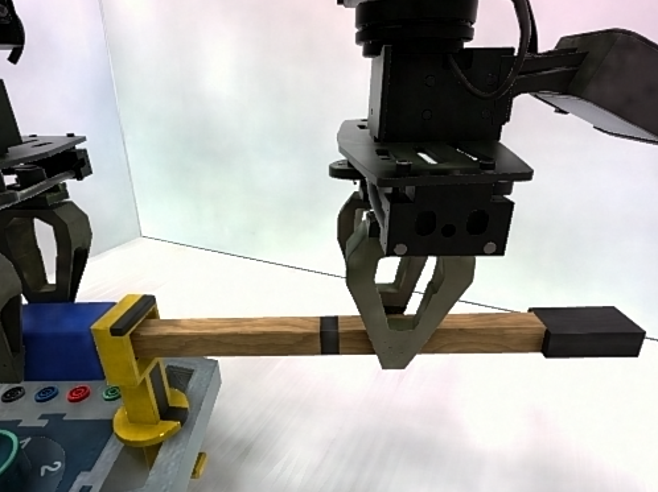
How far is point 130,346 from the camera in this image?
20.7cm

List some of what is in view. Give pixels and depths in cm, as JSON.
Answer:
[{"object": "yellow support", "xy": [163, 404], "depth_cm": 24.1}, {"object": "bar", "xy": [558, 334], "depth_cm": 20.7}]

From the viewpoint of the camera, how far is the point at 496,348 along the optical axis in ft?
0.71

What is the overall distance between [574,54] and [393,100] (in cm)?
6.9

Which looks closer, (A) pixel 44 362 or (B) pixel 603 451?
(A) pixel 44 362

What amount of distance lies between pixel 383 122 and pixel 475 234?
0.06 metres

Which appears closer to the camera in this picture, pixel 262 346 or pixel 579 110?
pixel 579 110

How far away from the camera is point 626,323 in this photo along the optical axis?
0.21 m

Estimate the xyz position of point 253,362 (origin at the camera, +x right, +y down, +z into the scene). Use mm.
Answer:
(-83, 127, 438)

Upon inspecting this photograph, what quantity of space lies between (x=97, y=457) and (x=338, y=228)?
7.32 inches

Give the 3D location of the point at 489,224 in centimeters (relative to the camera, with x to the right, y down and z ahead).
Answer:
(4.6, -0.6, 12.2)

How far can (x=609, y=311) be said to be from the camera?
224 millimetres

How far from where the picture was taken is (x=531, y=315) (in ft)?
0.73

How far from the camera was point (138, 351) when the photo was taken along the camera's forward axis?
0.22 m

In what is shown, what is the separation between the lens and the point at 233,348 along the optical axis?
0.712ft

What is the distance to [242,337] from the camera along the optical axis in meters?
0.21

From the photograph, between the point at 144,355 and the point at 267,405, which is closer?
the point at 144,355

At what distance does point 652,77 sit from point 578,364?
1.176 feet
